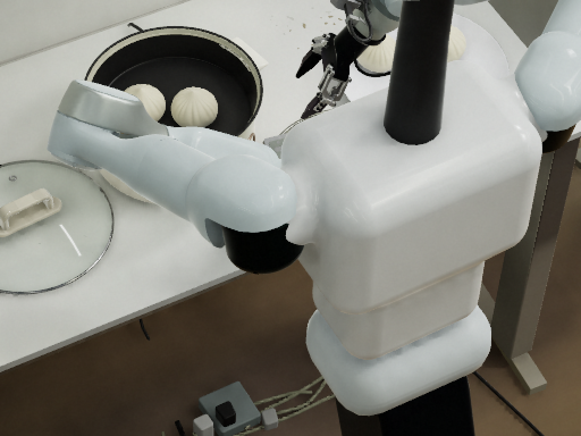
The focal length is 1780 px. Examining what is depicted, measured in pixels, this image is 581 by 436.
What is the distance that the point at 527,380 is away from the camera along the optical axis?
3.633m

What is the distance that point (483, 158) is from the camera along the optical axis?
223.3cm

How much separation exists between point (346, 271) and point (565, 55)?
16.36 inches

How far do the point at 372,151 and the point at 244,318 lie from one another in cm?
155.7

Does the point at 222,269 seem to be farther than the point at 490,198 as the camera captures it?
Yes

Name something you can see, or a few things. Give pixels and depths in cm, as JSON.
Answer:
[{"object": "steamed baozi", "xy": [192, 103], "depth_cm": 294.4}]

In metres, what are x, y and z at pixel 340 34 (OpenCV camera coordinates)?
(0.080, -0.289, 2.813)

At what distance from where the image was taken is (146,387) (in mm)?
3627

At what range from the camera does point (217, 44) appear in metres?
3.034

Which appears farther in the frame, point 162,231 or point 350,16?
point 162,231

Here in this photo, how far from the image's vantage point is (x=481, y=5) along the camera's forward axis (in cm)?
330.3

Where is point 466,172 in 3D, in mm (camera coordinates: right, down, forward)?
(220, -57, 2224)

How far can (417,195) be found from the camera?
220.1cm

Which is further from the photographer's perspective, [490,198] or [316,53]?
[316,53]

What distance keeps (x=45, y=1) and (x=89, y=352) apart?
33.89 inches

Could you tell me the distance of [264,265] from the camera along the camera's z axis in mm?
2223

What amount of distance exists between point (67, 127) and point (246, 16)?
91.2 centimetres

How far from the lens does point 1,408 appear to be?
3.586 meters
